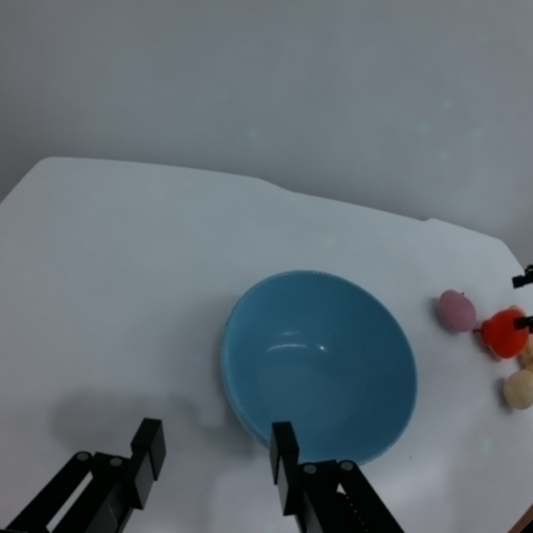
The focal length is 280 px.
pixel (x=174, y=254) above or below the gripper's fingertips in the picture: above
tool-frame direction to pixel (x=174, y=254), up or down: up
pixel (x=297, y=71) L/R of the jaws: right
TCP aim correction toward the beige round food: right: 0.372 metres, down: 0.121 metres
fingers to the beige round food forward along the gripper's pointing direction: 0.115 metres
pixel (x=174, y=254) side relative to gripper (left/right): left
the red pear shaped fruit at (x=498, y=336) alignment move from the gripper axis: right: 0.380 metres, down: 0.058 metres
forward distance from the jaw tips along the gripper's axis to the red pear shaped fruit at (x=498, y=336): 0.171 metres
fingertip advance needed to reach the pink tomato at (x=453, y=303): 0.195 metres
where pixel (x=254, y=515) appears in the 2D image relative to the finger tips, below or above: below
